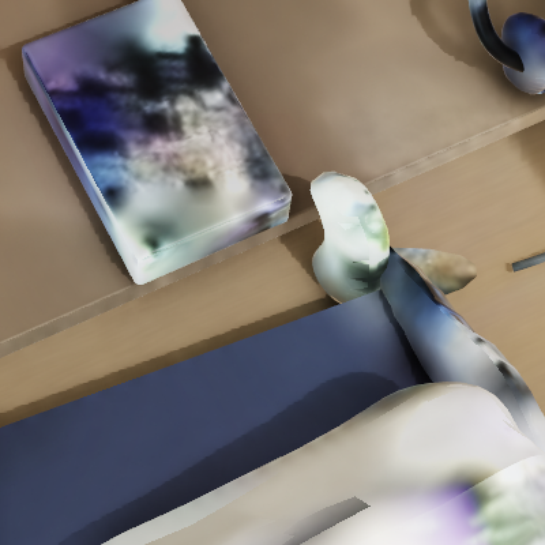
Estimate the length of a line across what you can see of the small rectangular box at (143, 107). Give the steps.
True size ≈ 12.1 cm
Endpoints: (95, 17), (220, 250)
Size in pixels = √((220 - 95)² + (250 - 17)²) = 264 px
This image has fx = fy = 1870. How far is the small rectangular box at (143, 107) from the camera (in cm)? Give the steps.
Depth = focal length × true size / size in pixels = 1870 × 12.1 / 264 = 85.7 cm
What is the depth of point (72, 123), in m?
0.808
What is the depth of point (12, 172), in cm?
82.5
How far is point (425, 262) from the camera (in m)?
0.853
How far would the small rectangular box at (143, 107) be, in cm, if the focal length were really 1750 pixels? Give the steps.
Depth = focal length × true size / size in pixels = 1750 × 12.1 / 264 = 80.2 cm
